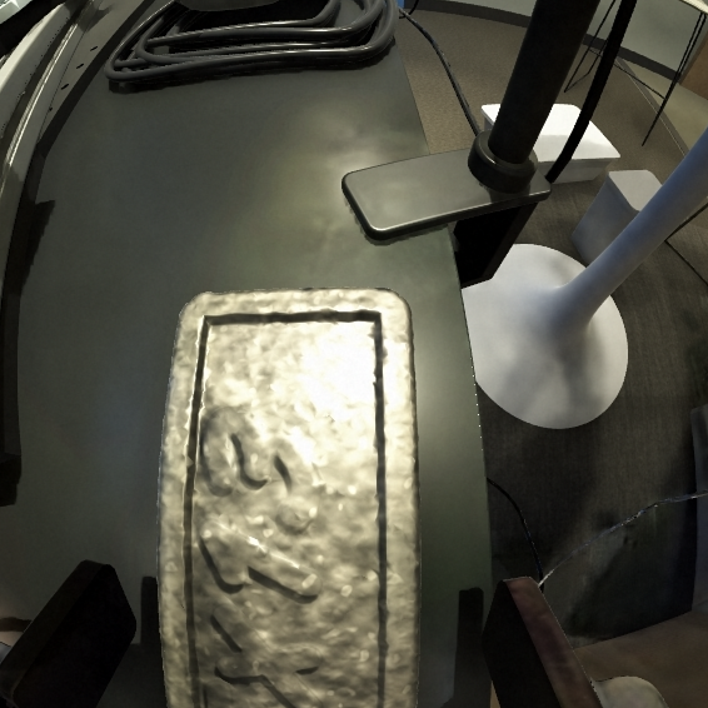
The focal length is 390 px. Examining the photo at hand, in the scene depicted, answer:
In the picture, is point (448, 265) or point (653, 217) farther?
point (653, 217)

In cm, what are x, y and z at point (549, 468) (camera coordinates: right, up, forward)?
(47.7, -27.4, 84.7)

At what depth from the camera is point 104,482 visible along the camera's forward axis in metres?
0.092

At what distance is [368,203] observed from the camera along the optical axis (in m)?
0.118

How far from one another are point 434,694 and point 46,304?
6.91 inches

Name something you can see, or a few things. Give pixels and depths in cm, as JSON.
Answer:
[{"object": "rectangular block", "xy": [329, 477], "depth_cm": 6.9}, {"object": "black cable coil", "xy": [310, 49], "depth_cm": 14.6}]

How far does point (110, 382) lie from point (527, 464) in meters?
0.929

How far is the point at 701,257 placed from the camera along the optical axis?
1097 mm

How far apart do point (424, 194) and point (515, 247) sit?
1.062 m

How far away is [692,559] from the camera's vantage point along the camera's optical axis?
2.408 ft

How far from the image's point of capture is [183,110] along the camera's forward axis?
145 mm

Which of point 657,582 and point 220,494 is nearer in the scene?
point 220,494

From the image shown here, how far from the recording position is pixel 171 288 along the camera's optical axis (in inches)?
4.45

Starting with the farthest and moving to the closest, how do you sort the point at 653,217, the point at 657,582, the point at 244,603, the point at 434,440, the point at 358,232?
the point at 657,582
the point at 653,217
the point at 358,232
the point at 434,440
the point at 244,603

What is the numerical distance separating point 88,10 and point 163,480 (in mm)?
383

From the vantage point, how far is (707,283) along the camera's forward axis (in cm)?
104.3

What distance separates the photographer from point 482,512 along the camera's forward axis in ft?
0.304

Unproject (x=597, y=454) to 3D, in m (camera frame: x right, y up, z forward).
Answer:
(0.627, -0.252, 0.855)
